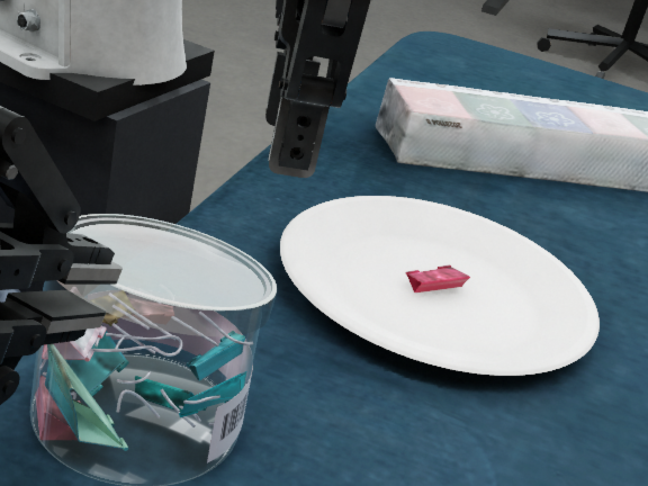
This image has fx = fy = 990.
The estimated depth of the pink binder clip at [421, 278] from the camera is 62.6 cm.
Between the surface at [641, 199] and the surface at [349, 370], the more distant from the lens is the surface at [641, 199].
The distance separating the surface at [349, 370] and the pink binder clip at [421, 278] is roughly 10.7 cm.
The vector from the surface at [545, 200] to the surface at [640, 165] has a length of 11.0 cm.
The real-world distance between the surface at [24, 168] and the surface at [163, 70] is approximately 51.6 cm.
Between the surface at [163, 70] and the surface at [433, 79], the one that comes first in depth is the surface at [163, 70].
